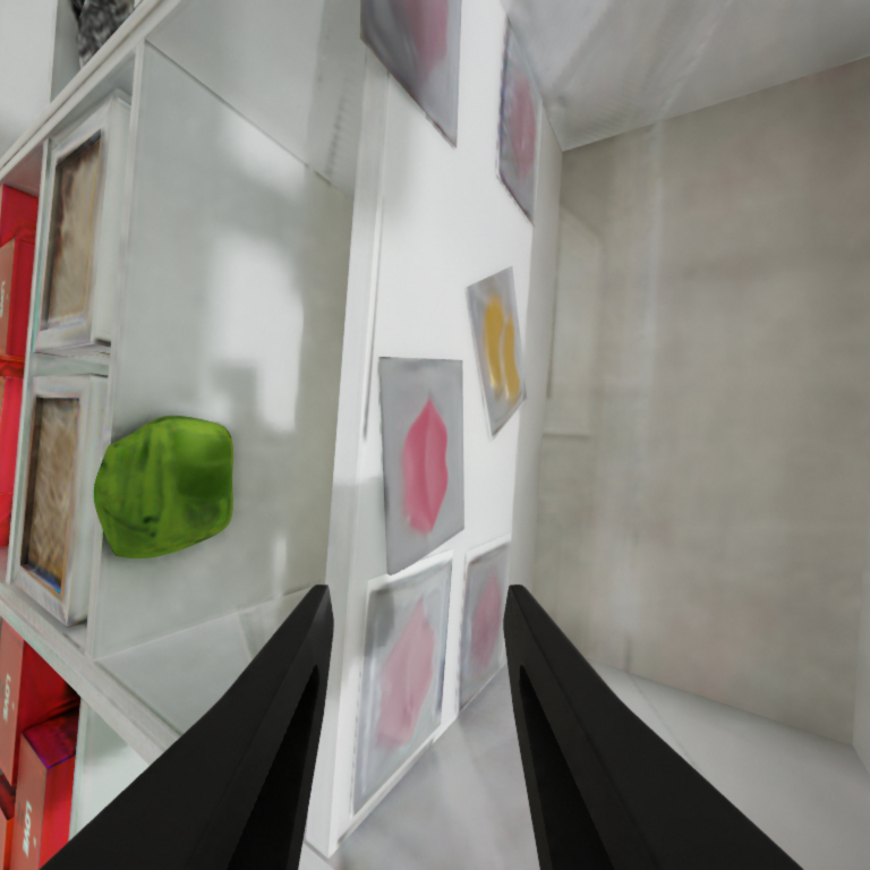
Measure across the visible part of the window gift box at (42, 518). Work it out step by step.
True span ≈ 22.3 cm
Endpoints: (35, 600), (57, 375)
Apparent span = √((57 − 35)² + (600 − 375)²) = 226 px
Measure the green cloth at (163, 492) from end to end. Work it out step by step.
True span ≈ 11.3 cm
Endpoints: (163, 416), (163, 554)
Apparent span = 554 − 416 = 138 px
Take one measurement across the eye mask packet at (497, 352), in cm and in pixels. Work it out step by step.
True span ≈ 10.8 cm
Endpoints: (489, 276), (506, 423)
Apparent span = √((506 − 489)² + (423 − 276)²) = 148 px
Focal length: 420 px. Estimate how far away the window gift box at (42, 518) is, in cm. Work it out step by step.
Depth = focal length × true span / apparent span = 420 × 22.3 / 226 = 41.4 cm
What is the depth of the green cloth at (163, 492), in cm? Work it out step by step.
Depth = focal length × true span / apparent span = 420 × 11.3 / 138 = 34.4 cm
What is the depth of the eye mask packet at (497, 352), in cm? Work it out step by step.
Depth = focal length × true span / apparent span = 420 × 10.8 / 148 = 30.6 cm
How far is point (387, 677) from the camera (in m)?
0.208
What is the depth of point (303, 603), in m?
0.081
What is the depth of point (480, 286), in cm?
27.5
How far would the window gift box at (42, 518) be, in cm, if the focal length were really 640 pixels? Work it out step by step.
Depth = focal length × true span / apparent span = 640 × 22.3 / 226 = 63.2 cm
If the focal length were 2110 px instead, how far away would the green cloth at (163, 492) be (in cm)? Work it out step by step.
Depth = focal length × true span / apparent span = 2110 × 11.3 / 138 = 172.8 cm
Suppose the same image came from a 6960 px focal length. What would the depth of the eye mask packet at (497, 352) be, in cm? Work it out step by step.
Depth = focal length × true span / apparent span = 6960 × 10.8 / 148 = 507.9 cm
